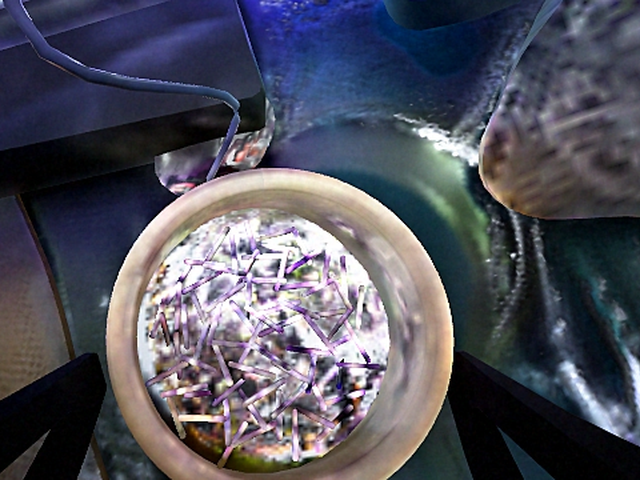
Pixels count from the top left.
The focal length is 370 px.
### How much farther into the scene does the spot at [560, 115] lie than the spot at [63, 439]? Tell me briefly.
The spot at [560, 115] sits 0.036 m further back.

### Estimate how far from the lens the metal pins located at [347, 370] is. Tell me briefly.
Around 0.105 m.

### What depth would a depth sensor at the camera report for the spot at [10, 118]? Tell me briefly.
0.103 m from the camera.

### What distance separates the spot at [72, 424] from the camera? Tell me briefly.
Depth: 0.087 m.

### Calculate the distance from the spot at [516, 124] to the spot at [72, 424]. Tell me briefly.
0.152 m

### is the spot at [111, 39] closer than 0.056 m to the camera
No

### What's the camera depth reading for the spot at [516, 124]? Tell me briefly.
It's roughly 0.124 m from the lens.

